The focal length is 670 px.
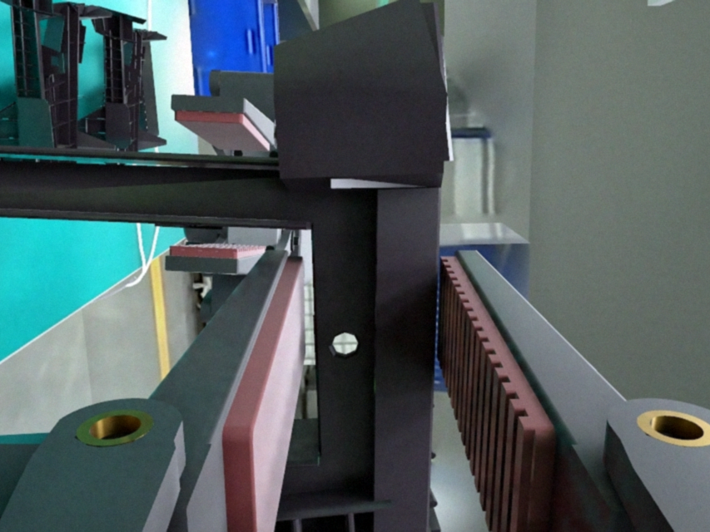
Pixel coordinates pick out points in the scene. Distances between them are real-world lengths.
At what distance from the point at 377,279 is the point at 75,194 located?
56mm

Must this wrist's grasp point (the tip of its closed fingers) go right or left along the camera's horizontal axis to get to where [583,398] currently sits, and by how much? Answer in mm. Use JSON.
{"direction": "right", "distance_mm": 21}

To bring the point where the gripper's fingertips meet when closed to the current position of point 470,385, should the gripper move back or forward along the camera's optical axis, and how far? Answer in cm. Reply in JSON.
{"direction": "back", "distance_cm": 3.6}

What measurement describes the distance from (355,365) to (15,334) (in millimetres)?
586

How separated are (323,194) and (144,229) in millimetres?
931

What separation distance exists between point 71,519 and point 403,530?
0.326ft

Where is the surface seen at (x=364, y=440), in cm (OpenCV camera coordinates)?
(0.2, 3.5, 13.3)

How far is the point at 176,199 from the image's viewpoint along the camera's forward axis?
12.1 cm

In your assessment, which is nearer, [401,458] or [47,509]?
[47,509]

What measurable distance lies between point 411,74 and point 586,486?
0.224ft

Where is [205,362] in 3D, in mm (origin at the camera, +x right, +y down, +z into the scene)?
(-18, 11, 80)

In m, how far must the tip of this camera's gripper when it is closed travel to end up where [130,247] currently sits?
0.865

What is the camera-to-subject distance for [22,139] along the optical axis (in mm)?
558

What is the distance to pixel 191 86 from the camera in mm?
1297

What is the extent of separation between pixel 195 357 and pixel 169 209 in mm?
48

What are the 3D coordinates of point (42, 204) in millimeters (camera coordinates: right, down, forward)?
(-56, -11, 119)

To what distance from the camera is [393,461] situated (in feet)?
0.422

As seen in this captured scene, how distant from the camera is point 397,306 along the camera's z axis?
0.123 m

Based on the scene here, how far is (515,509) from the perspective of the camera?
0.070 metres

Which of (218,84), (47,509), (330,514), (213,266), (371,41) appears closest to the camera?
(47,509)

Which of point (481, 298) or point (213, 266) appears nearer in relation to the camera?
point (481, 298)

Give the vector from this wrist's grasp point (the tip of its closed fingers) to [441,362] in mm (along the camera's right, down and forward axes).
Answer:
(14, 10, -2)

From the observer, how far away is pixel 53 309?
701mm

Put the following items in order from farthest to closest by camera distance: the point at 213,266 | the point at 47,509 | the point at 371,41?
the point at 213,266, the point at 371,41, the point at 47,509

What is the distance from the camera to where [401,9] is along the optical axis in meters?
0.102

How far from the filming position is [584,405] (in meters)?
0.069

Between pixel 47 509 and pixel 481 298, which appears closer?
pixel 47 509
